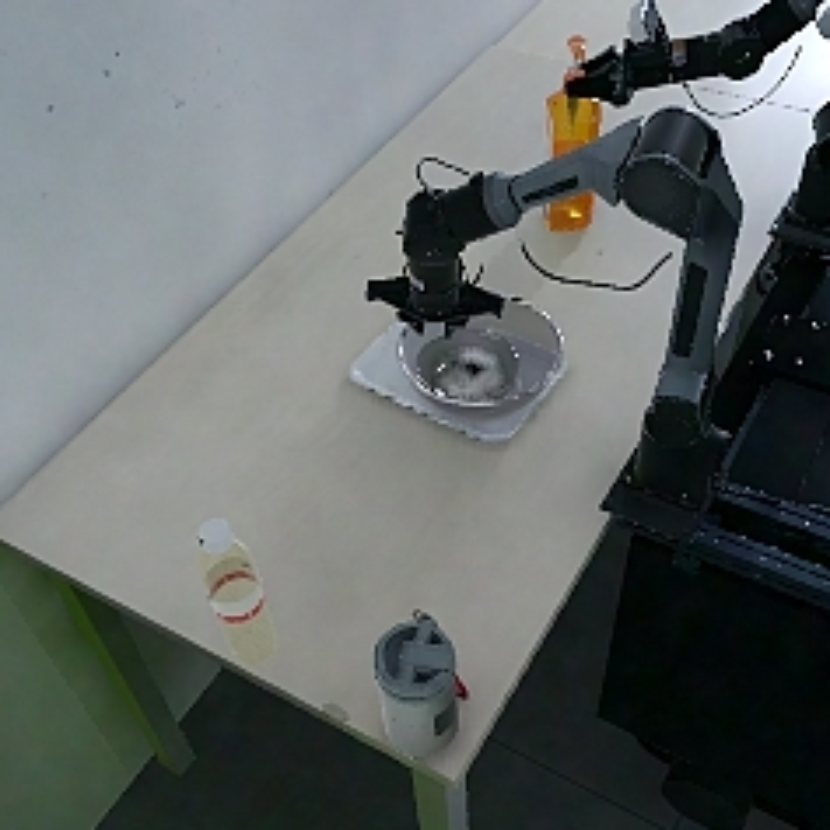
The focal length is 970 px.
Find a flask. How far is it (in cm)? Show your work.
Pixel: (429, 677)
Endpoints: (378, 691), (458, 676)
Size in pixels = √((458 - 378)² + (691 - 676)²) = 81 px
Real size ≈ 7.5 cm
Distance from the camera = focal length × real size / size in pixels = 970 × 7.5 / 81 = 89.8 cm
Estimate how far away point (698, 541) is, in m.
1.115
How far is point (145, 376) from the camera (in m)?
1.405
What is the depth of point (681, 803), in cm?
164.1
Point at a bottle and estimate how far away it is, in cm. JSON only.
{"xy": [257, 632], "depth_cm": 102.9}
